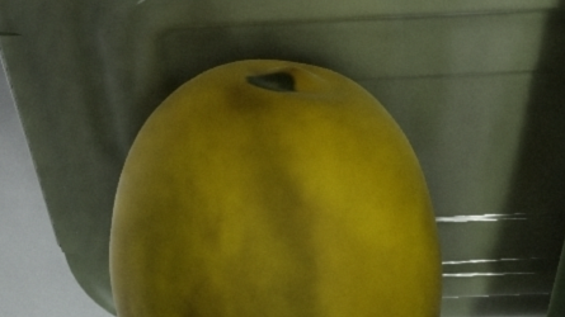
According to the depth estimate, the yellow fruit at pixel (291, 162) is 94 millimetres from the camera.
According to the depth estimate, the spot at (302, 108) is 98 millimetres from the camera.
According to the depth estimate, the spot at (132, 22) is 117 millimetres from the camera.
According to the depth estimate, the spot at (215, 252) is 93 millimetres from the camera.
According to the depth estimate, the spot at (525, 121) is 133 millimetres from the camera.
